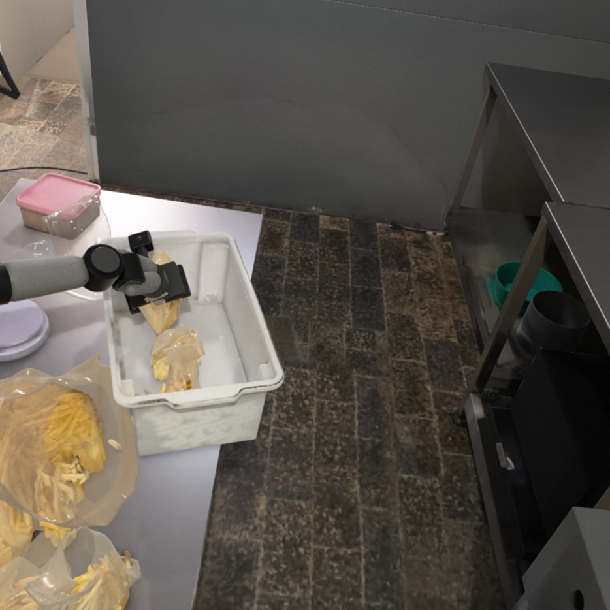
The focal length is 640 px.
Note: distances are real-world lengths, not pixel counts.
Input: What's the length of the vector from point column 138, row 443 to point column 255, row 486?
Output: 1.07 m
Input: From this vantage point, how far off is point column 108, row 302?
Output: 1.12 m
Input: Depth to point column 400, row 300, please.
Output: 2.91 m
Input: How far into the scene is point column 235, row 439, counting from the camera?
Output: 1.12 m
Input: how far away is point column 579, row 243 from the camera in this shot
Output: 1.70 m
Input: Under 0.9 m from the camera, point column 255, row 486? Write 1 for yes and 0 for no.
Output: 0
